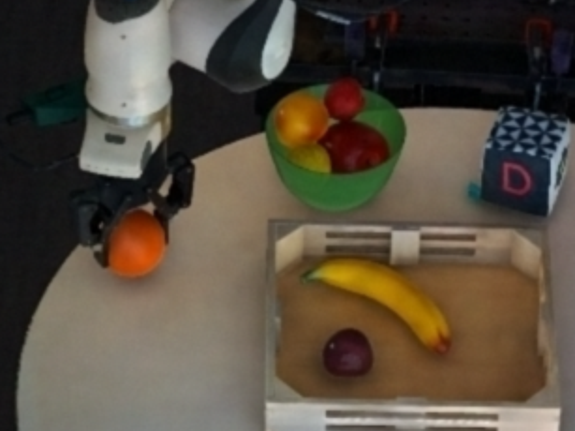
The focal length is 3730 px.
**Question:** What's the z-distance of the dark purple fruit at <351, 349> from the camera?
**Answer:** 384 cm

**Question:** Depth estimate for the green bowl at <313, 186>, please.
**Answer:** 401 cm

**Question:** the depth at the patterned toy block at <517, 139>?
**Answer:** 404 cm

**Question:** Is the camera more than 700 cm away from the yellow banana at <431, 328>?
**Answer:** no

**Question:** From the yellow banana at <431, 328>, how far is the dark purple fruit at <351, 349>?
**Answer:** 10 cm

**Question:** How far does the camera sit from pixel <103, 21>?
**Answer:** 374 cm

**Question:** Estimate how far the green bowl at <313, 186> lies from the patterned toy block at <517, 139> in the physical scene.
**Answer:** 23 cm

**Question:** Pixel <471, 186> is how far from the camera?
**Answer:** 409 cm

